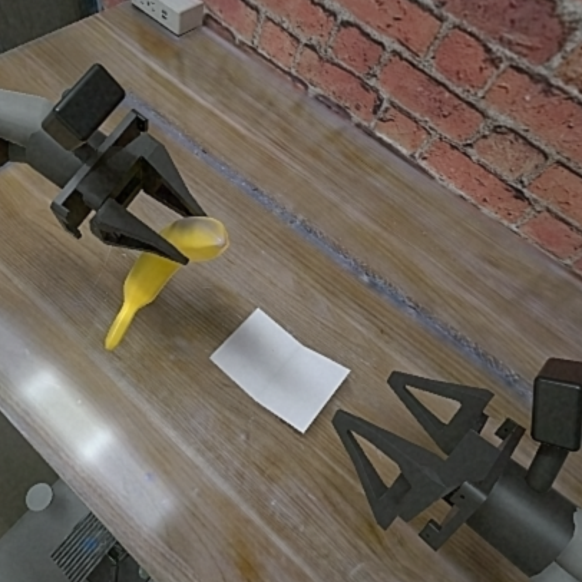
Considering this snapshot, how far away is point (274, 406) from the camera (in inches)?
18.96

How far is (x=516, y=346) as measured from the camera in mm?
639

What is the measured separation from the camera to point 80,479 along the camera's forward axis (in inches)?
15.72

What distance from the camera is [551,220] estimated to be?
69.8 cm

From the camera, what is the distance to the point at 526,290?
69.6cm

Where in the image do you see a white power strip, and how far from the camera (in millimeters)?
(185, 6), 751 millimeters

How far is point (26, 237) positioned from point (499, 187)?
739 mm

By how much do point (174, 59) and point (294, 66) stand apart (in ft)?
0.768

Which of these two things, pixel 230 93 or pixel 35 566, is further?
pixel 35 566

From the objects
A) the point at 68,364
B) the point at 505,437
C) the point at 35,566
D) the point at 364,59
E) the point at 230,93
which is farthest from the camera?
the point at 35,566

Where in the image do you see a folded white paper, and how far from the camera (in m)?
(287,361), 0.525 m

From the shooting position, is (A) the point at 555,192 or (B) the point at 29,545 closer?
(A) the point at 555,192

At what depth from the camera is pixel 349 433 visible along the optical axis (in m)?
0.307

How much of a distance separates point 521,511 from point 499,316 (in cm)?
43.4

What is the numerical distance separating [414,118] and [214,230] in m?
0.563

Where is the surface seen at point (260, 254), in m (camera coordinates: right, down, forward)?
(-0.053, -0.055, 0.593)

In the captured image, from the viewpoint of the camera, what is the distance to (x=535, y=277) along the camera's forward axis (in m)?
0.714

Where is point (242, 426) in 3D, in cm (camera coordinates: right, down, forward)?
(-6.3, 16.5, 47.4)

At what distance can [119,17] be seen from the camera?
0.762 metres
